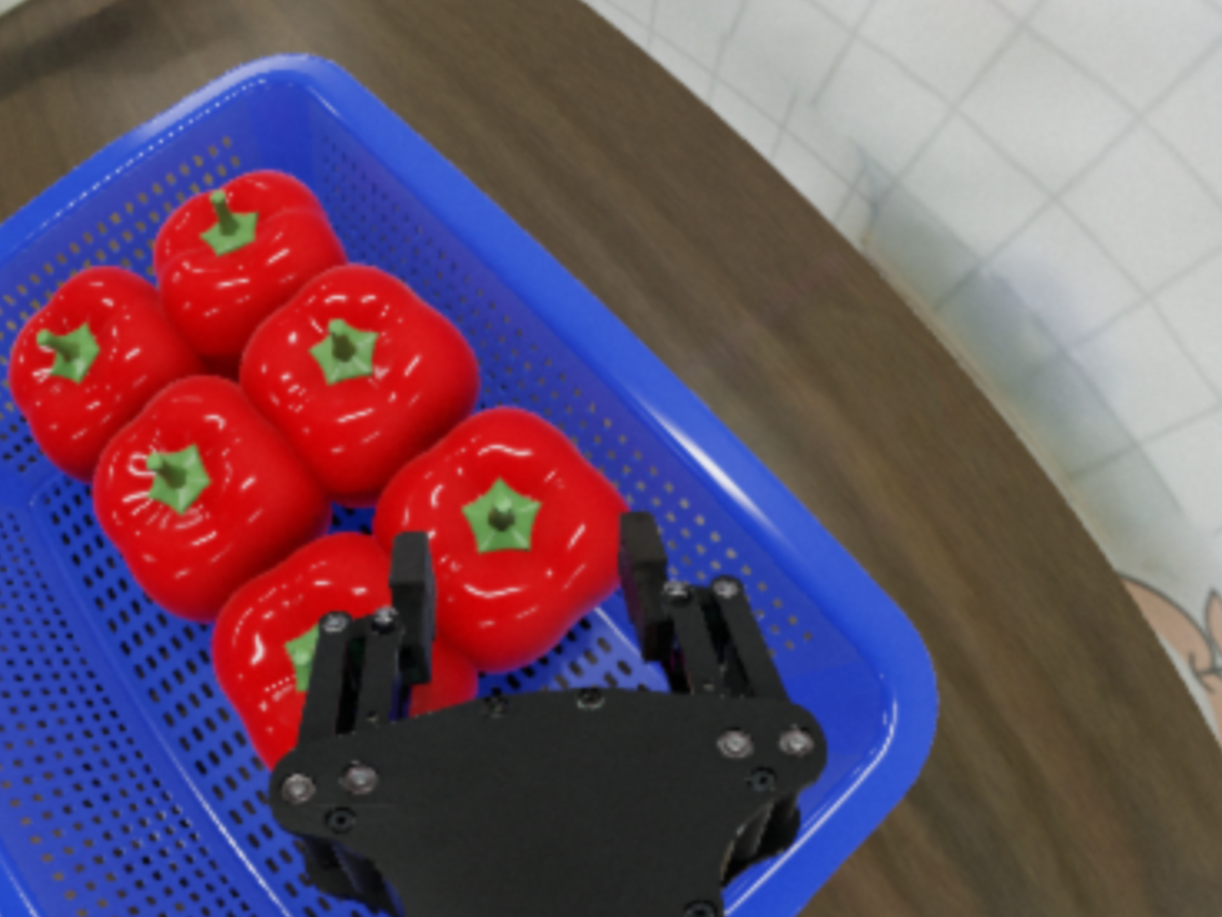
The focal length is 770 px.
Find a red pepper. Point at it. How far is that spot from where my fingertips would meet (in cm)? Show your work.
Where the fingertips would meet: pixel (526, 563), depth ≈ 17.3 cm
Red pepper: pixel (353, 350), depth ≈ 24.2 cm
Forward = object depth − fingertip depth = 24.2 − 17.3 = 6.9 cm
Right of the fingertips ≈ -5.3 cm
Down from the fingertips ≈ -5.3 cm
Distance = √(forward² + right² + down²) = √(6.9² + (-5.3)² + (-5.3)²) = 10.2 cm
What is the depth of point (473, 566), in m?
0.215
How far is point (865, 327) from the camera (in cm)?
35.4
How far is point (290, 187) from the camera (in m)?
0.275
